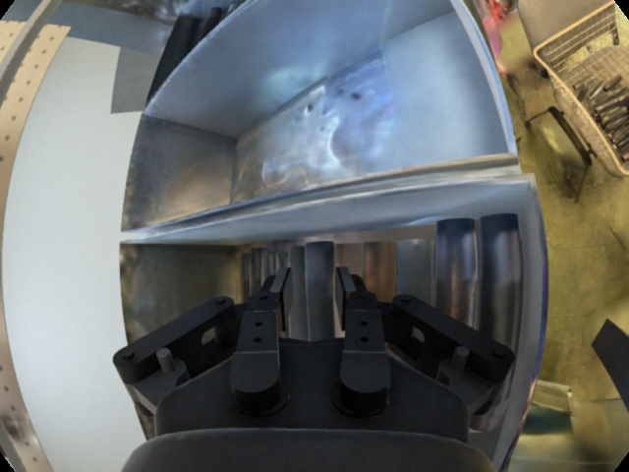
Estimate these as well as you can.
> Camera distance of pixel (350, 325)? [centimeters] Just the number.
8.0
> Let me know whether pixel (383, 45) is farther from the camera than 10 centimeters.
Yes.
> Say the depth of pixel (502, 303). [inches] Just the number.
3.4
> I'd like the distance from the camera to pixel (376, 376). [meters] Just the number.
0.054
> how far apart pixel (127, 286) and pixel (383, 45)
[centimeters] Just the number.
30.7
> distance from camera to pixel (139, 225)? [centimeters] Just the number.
22.8
